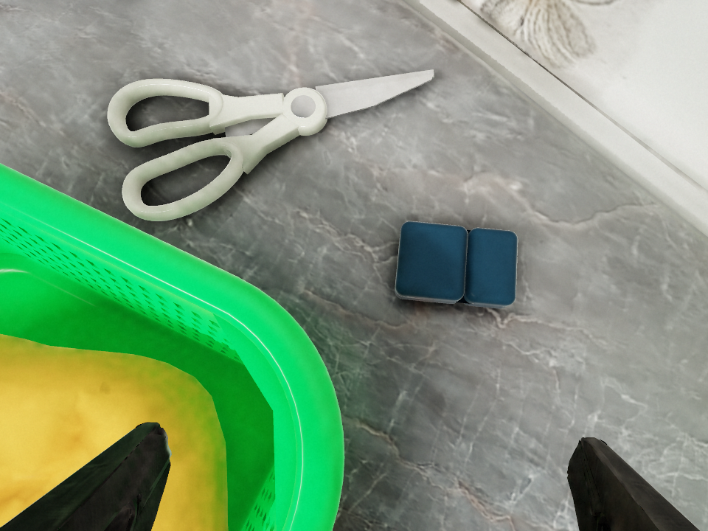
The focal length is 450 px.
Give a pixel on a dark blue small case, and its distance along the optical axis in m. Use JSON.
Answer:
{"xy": [434, 251], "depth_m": 0.232}

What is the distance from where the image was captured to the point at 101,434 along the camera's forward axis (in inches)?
6.59

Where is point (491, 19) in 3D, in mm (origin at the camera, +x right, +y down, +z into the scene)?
(98, -174, 309)

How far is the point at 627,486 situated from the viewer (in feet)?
0.257

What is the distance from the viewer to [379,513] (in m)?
0.228

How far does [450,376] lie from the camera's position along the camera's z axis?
241 millimetres

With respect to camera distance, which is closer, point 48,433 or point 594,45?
point 48,433

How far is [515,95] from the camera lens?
0.907 feet

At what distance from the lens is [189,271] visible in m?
0.155

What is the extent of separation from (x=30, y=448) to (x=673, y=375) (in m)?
0.297

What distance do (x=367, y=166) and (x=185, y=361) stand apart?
0.150 metres

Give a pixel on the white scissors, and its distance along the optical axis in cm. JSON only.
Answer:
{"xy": [305, 115], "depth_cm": 26.4}

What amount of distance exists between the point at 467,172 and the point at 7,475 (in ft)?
0.820

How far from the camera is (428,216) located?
0.856ft

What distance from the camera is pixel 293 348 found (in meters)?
0.147

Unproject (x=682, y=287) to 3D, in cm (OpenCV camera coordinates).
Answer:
(19.1, 1.3, 24.5)

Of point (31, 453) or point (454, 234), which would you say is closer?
point (31, 453)

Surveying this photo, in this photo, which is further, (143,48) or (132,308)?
(143,48)

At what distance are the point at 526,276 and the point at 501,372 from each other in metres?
0.056
